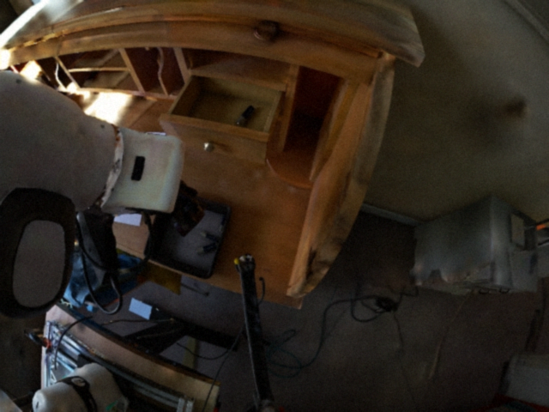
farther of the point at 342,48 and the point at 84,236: the point at 342,48
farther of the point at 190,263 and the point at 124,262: the point at 124,262
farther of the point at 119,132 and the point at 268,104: the point at 268,104
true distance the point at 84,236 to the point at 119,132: 13.8 cm
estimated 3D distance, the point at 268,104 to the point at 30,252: 47.6 cm
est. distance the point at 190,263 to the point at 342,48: 52.1 cm
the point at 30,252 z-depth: 9.3 cm
